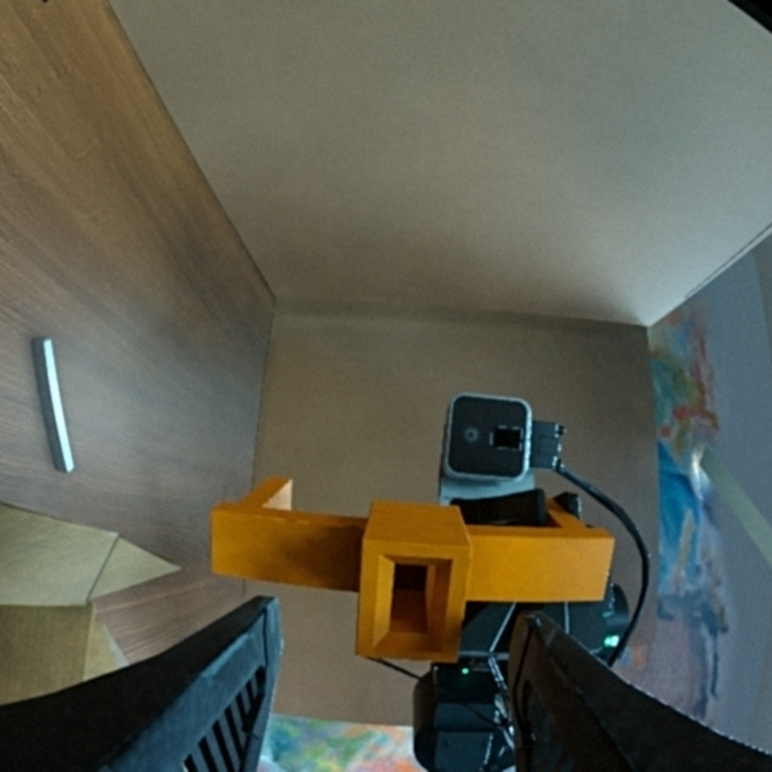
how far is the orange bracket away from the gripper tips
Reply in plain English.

It's 0.030 metres.

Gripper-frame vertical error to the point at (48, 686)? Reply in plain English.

You'd move 0.099 metres down.

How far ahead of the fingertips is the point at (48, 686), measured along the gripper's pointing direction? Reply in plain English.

Close to 0.036 metres.

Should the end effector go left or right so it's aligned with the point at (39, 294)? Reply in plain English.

left

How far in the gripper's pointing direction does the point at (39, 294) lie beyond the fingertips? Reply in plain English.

Close to 0.228 metres.

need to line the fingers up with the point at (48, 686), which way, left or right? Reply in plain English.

I'm going with left.

